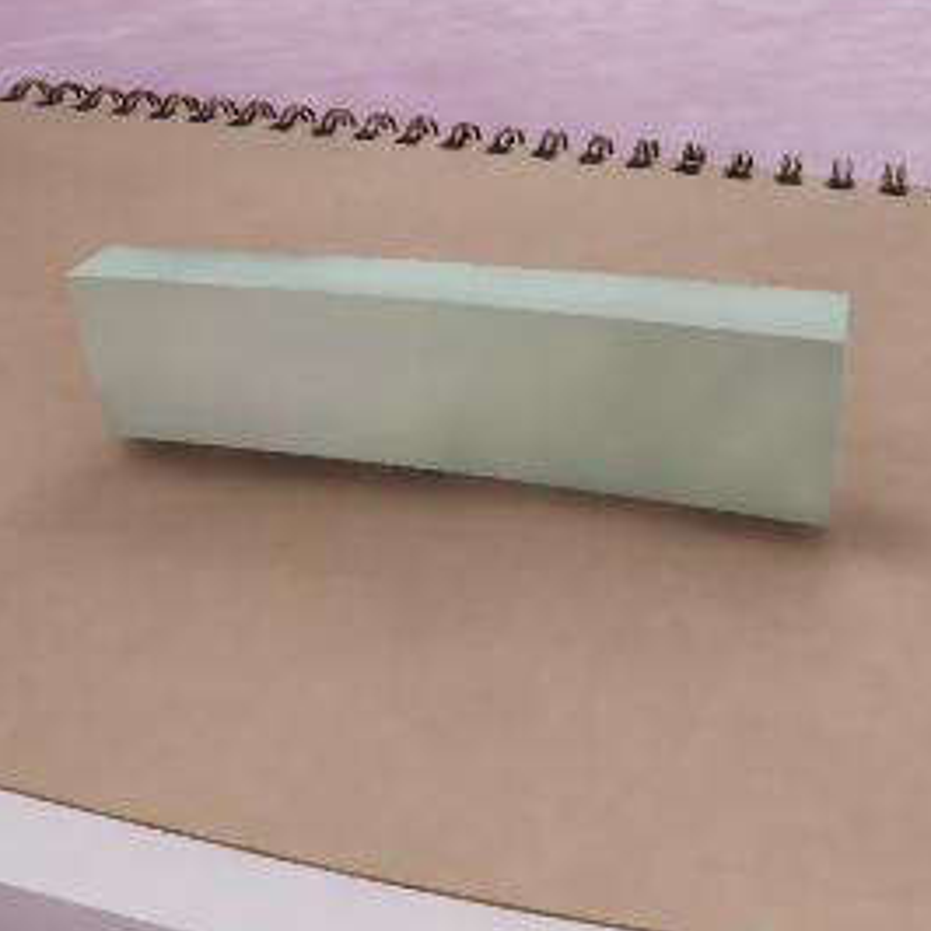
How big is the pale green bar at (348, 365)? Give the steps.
Actual size ≈ 7.6 cm
Opposite edges: (84, 341), (839, 410)
Size in pixels = sqrt((839 - 84)^2 + (410 - 341)^2) = 758 px
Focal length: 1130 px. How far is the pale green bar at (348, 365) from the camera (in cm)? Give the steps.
Depth = focal length * actual size / size in pixels = 1130 * 7.6 / 758 = 11.3 cm
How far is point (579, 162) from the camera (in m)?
0.19
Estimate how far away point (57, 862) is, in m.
0.08
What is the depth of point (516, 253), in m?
0.17
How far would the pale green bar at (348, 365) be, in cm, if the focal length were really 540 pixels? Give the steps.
Depth = focal length * actual size / size in pixels = 540 * 7.6 / 758 = 5.4 cm
